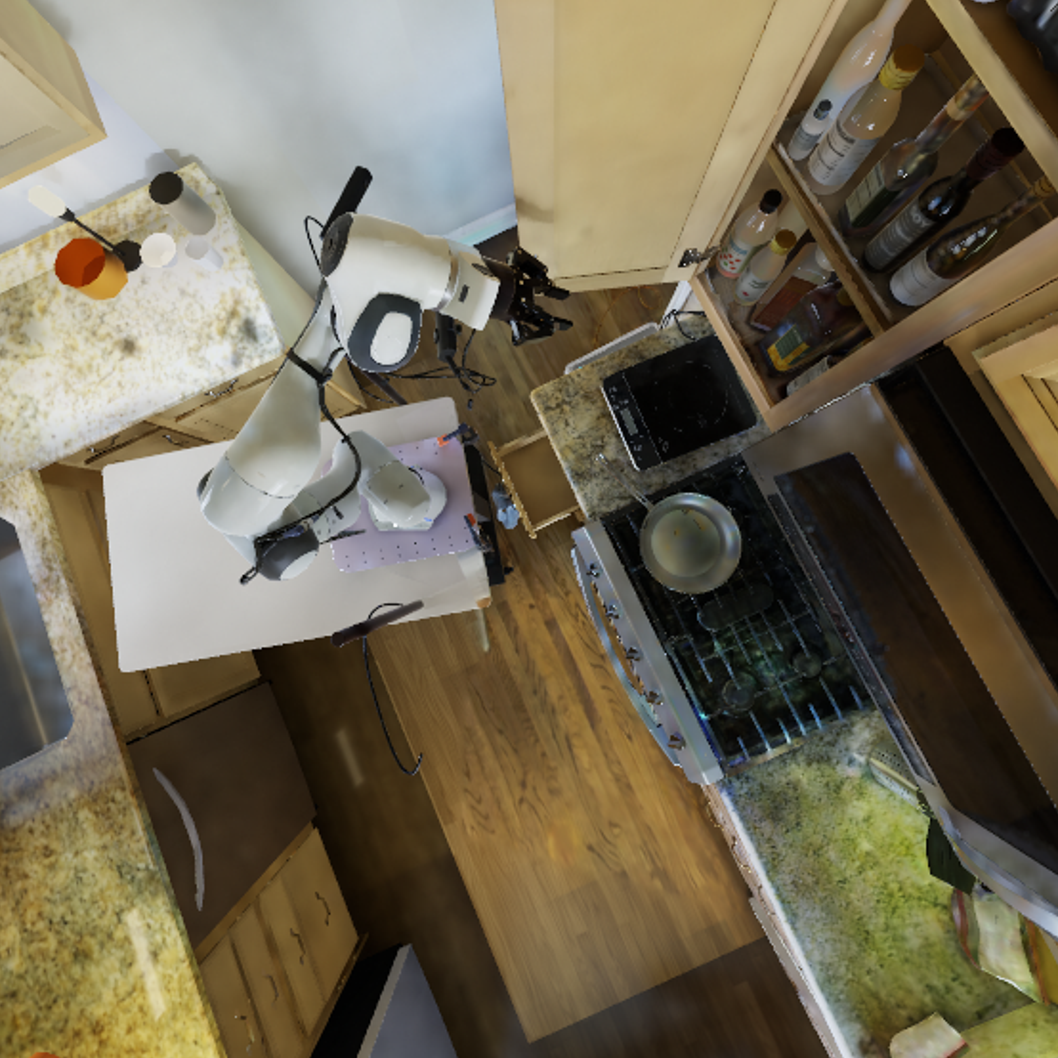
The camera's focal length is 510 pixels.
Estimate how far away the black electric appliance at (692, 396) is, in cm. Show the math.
Real size: about 36.2 cm
Opposite edges: (616, 427), (738, 378)
Apparent size = sqrt((738 - 616)^2 + (427 - 378)^2) = 131 px
Depth = focal length * real size / apparent size = 510 * 36.2 / 131 = 140.9 cm
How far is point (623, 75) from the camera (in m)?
0.564
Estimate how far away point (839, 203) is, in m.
0.680
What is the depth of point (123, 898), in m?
1.428
